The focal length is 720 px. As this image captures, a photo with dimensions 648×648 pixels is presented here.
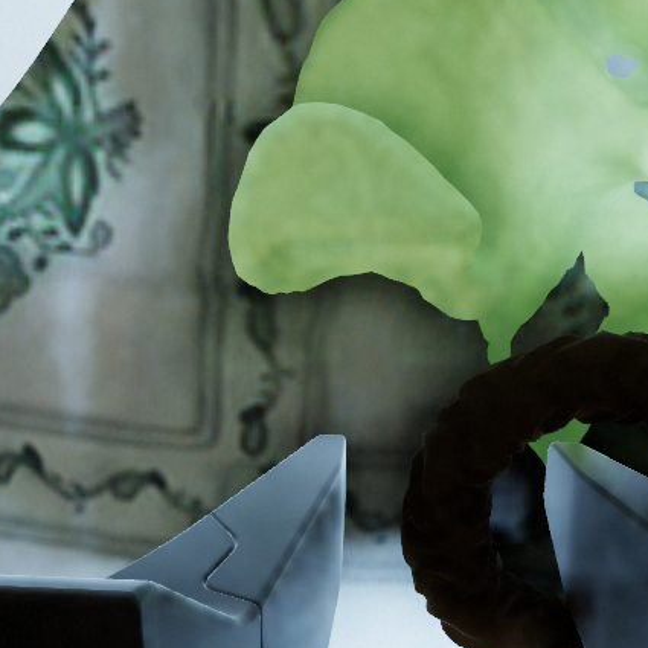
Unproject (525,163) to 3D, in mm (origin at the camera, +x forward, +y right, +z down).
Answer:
(93, 26, -21)

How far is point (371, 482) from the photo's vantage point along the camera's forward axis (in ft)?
0.369

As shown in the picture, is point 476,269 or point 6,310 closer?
point 476,269

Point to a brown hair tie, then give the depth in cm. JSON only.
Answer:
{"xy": [508, 404], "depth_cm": 8.8}

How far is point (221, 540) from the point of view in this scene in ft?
0.227

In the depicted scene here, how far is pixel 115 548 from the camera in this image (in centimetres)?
11.8

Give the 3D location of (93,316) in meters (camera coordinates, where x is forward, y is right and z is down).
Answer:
(0.110, -0.035, -0.001)

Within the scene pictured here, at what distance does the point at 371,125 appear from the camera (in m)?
0.080

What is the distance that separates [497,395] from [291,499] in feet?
0.094

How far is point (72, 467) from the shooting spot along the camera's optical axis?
116 mm

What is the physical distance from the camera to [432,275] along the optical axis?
88mm

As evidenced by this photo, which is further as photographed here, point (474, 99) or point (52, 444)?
point (52, 444)

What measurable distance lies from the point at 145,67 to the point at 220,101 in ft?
0.038

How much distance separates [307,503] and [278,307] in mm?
36

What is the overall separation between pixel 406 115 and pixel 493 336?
35 mm

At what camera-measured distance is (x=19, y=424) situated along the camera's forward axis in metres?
0.117

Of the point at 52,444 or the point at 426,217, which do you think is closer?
the point at 426,217

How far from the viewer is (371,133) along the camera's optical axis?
79 mm
